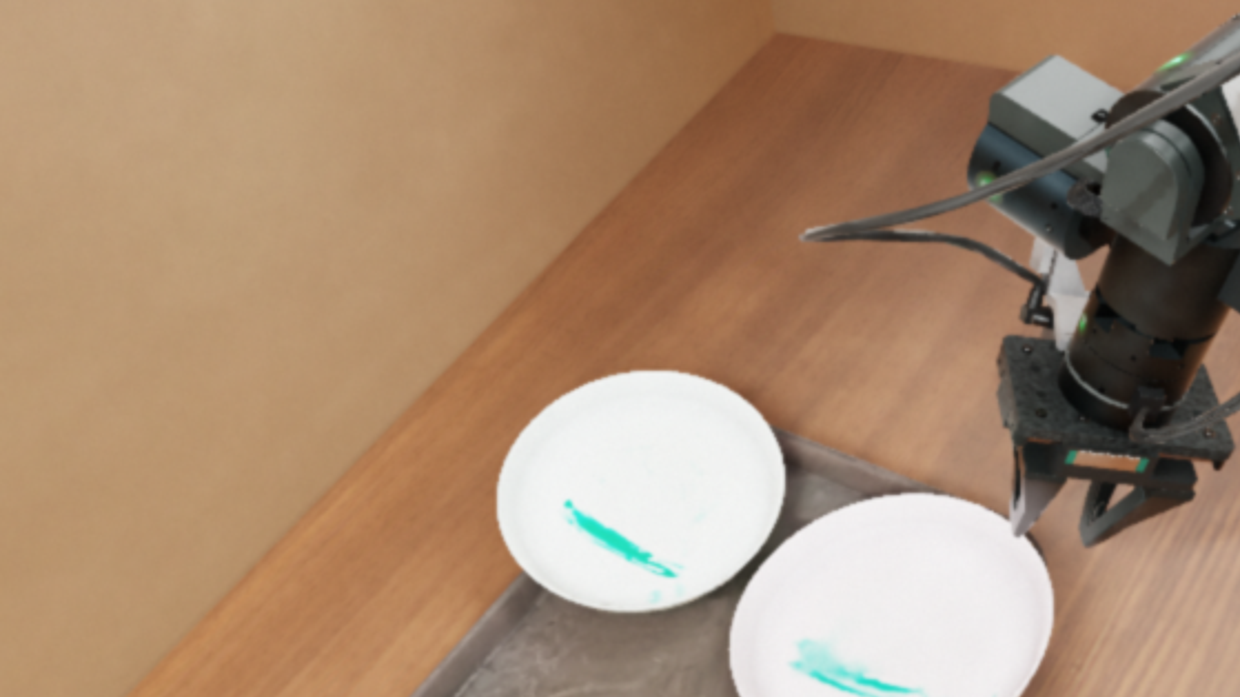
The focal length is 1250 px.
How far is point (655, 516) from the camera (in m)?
0.807
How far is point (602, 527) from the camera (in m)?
0.804
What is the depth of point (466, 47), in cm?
90.3
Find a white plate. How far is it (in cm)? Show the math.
Pixel: (954, 651)
Edges: (732, 631), (1050, 631)
Size in pixels = 1050 - 732 = 318 px
True size: about 18.2 cm
Depth = focal length * true size / size in pixels = 1250 * 18.2 / 318 = 71.5 cm
